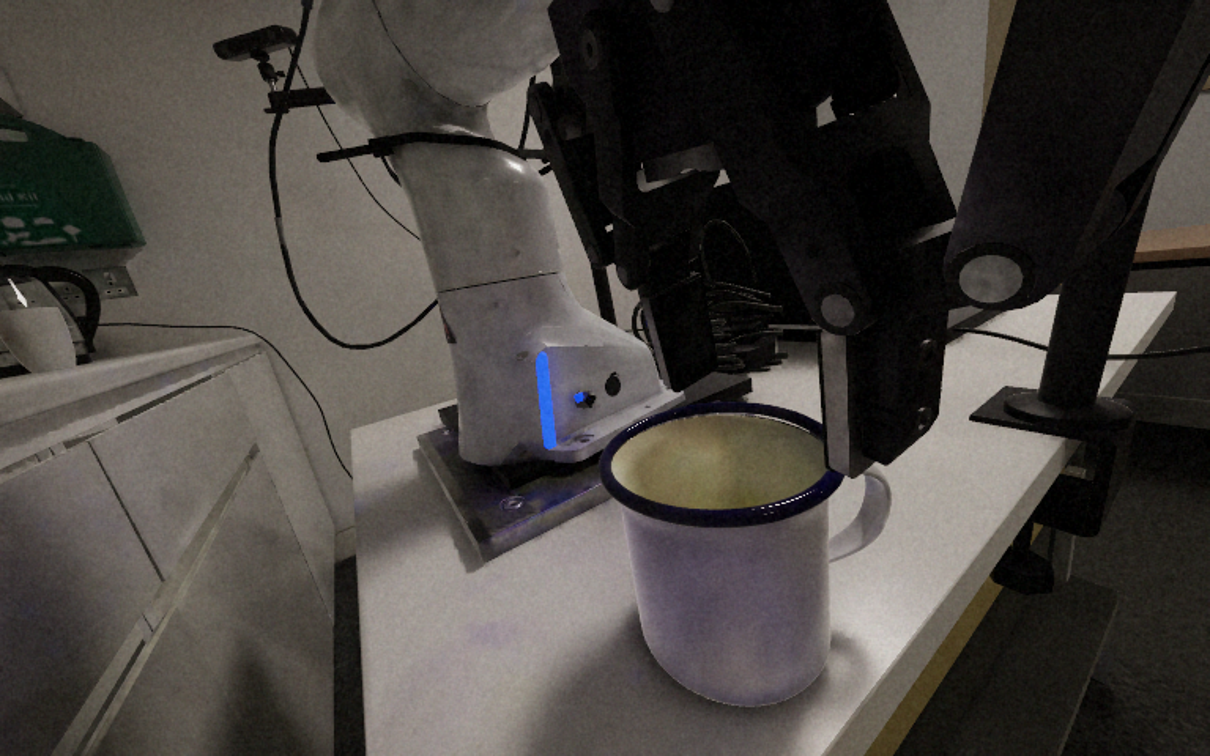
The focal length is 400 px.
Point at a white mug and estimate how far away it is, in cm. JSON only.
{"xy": [752, 531], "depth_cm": 12.0}
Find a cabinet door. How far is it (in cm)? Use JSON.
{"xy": [278, 707], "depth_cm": 57.8}
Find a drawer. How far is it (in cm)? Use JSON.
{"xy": [150, 479], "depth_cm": 45.1}
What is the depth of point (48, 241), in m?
1.024
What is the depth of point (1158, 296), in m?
0.550
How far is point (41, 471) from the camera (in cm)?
31.3
